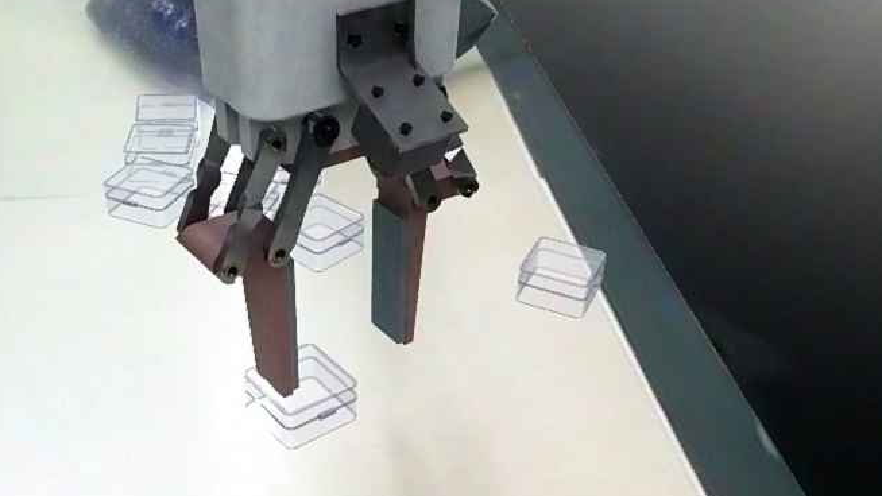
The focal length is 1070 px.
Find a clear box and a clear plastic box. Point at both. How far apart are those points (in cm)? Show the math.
Clear box: pixel (163, 201), depth ≈ 57.7 cm
Clear plastic box: pixel (553, 266), depth ≈ 54.2 cm
Gap across the image ≈ 21.0 cm
Depth gap = 57.7 - 54.2 = 3.5 cm
Straight-line distance = √(gap across the image² + depth gap²) = √(21.0² + 3.5²) = 21.3 cm
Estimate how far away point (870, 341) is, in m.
0.554
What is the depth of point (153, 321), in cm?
51.8
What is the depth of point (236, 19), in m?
0.311
